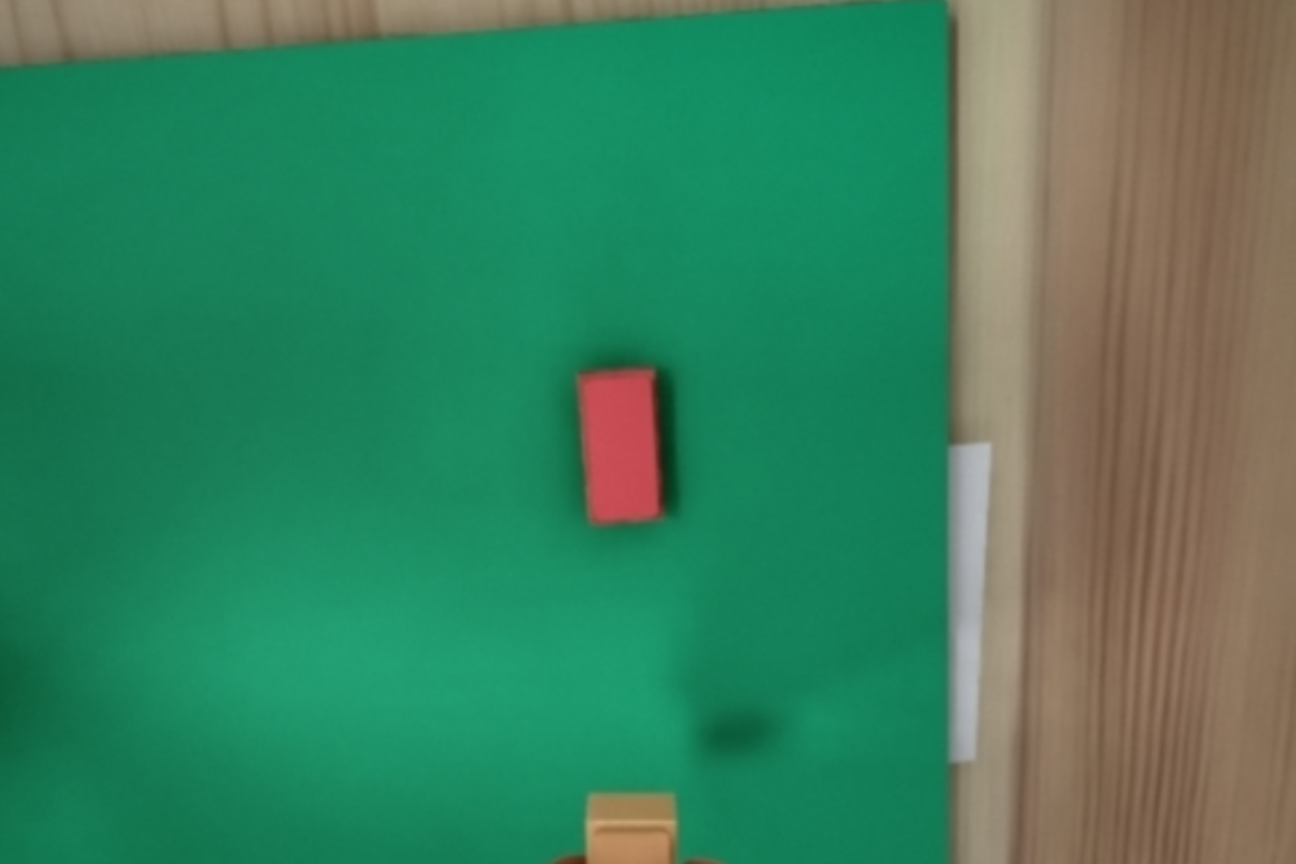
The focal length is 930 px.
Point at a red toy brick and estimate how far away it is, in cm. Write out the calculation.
Location: (626, 424)
Edge pixels: (615, 368), (626, 521)
Size in pixels = √((626 − 615)² + (521 − 368)²) = 153 px
Actual size ≈ 3.2 cm
Distance from the camera = focal length × actual size ÷ size in pixels = 930 × 3.2 ÷ 153 = 19.5 cm
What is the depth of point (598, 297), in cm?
19.3
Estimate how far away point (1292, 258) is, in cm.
21.8
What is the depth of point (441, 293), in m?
0.190
